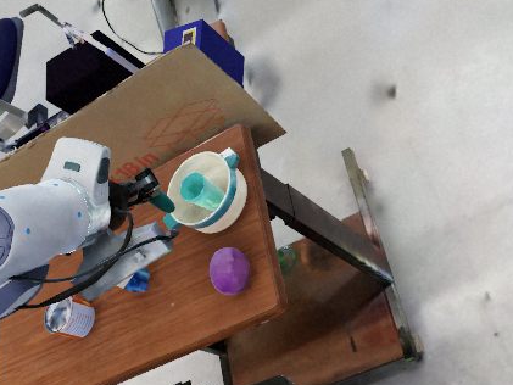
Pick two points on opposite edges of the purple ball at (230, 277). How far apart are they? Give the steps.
Actual span ≈ 6.9 cm
Edges: (230, 247), (230, 294)
Span in the image = 294 − 247 = 47 px
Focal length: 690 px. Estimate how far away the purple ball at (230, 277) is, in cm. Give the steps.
Distance = focal length × actual span ÷ span in the image = 690 × 6.9 ÷ 47 = 101.3 cm
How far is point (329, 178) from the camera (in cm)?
197.4
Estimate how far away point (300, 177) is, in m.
2.03
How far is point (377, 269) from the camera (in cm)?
159.5
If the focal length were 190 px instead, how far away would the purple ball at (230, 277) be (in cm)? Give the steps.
Distance = focal length × actual span ÷ span in the image = 190 × 6.9 ÷ 47 = 27.9 cm
